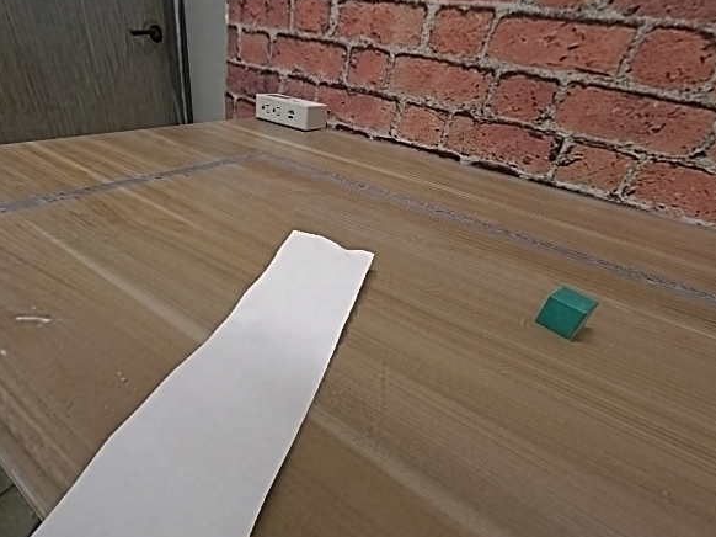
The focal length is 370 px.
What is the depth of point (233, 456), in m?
0.172
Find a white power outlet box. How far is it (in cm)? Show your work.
Position in the image: (281, 106)
Edge pixels: (255, 105), (325, 120)
Apparent size = √((325 - 255)² + (120 - 105)²) = 72 px
Real size ≈ 15.4 cm
Distance = focal length · real size / apparent size = 370 · 15.4 / 72 = 79.1 cm
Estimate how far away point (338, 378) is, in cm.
22.5
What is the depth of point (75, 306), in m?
0.254
